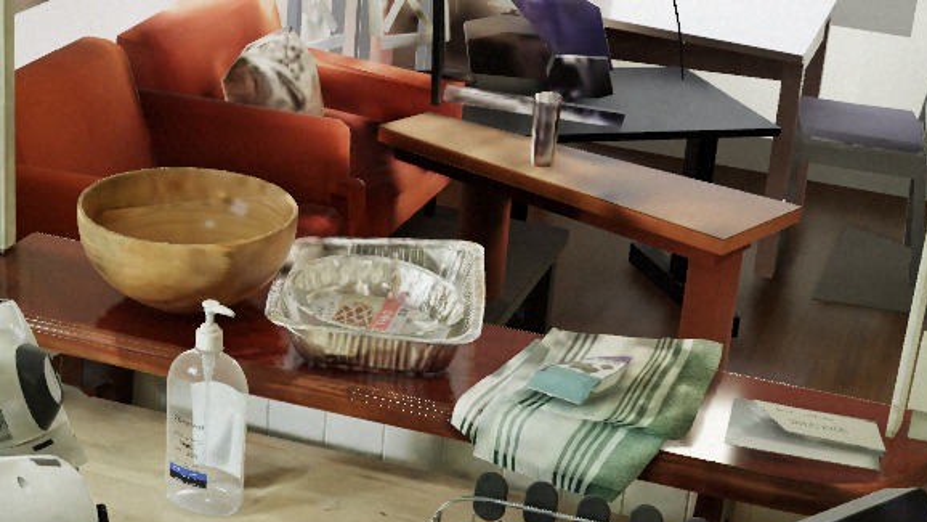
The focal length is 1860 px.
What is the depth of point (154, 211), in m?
2.522
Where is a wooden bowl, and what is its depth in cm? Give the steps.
Location: (199, 240)
Opposite edges: (82, 240), (293, 240)
Span in pixels = 293 - 82 = 211 px
True span ≈ 26.3 cm
Depth = focal length × true span / span in pixels = 1860 × 26.3 / 211 = 231.8 cm
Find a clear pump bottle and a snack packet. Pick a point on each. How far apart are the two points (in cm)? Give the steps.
Clear pump bottle: at (199, 468), depth ≈ 221.7 cm
Snack packet: at (570, 383), depth ≈ 220.9 cm
Gap in the image plane ≈ 45.2 cm
Depth gap = 221.7 - 220.9 = 0.8 cm
Distance = √(gap in the image plane² + depth gap²) = √(45.2² + 0.8²) = 45.2 cm
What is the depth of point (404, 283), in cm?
246.5
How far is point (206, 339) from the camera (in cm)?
217.6
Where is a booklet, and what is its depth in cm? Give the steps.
Location: (781, 431)
Opposite edges: (728, 419), (885, 447)
Span in pixels = √((885 - 728)² + (447 - 419)²) = 159 px
True span ≈ 18.9 cm
Depth = focal length × true span / span in pixels = 1860 × 18.9 / 159 = 221.1 cm
